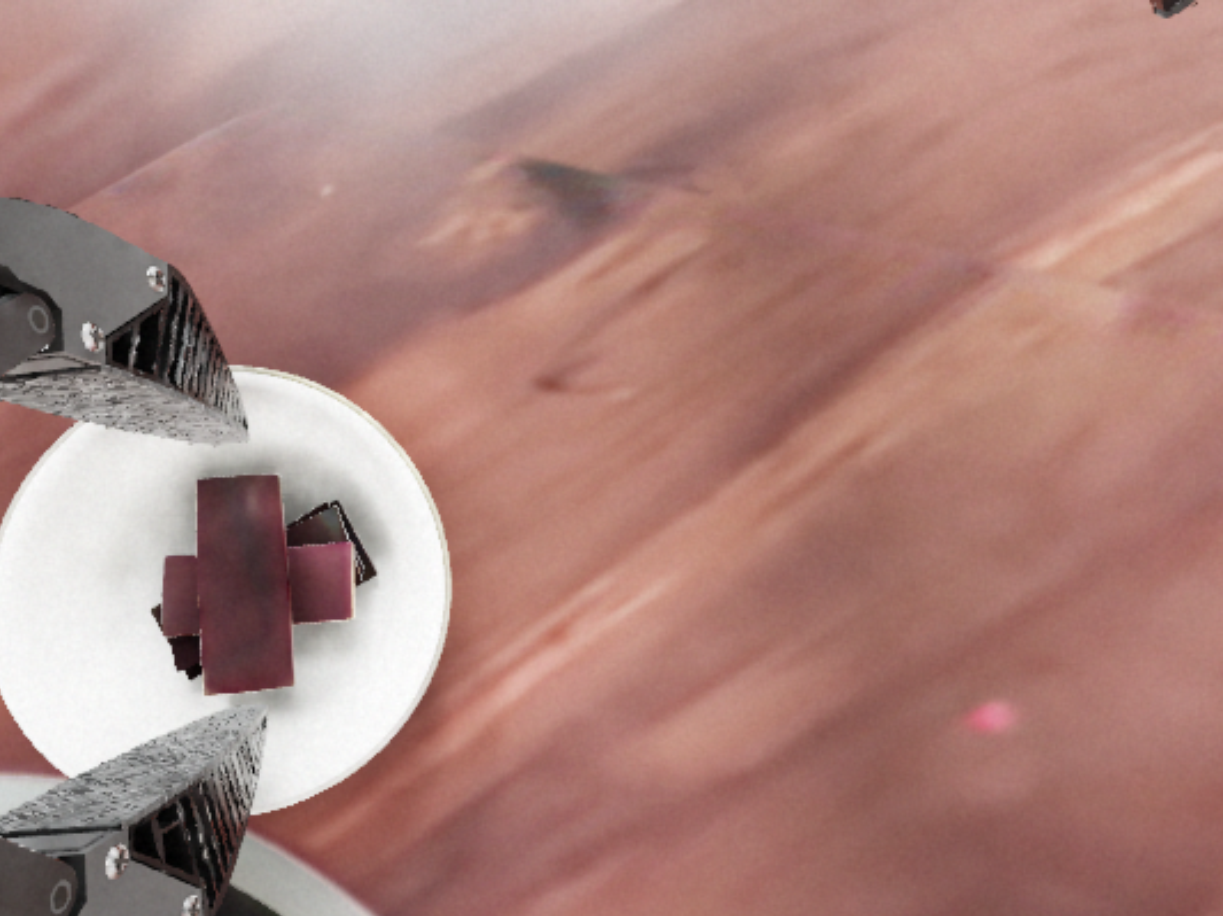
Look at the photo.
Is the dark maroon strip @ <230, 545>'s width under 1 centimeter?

no

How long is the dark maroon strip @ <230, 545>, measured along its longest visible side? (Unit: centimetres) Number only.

5.9

